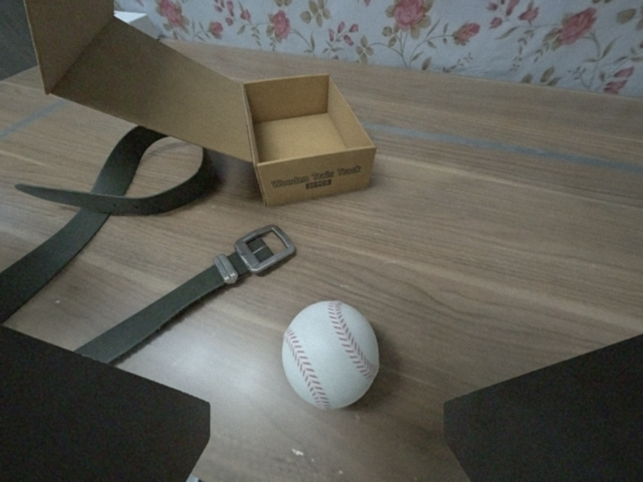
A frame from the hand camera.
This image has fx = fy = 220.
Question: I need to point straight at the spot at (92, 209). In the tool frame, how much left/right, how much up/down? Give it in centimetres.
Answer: Left: 28.7 centimeters, up: 9.8 centimeters.

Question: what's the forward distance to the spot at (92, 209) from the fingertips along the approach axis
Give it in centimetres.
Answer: 20.5 centimeters.

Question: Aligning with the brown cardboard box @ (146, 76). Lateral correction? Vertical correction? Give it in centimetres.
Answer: Left: 17.6 centimeters, up: 22.2 centimeters.

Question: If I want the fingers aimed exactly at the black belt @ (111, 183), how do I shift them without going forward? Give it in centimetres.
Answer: Left: 28.5 centimeters, up: 13.7 centimeters.

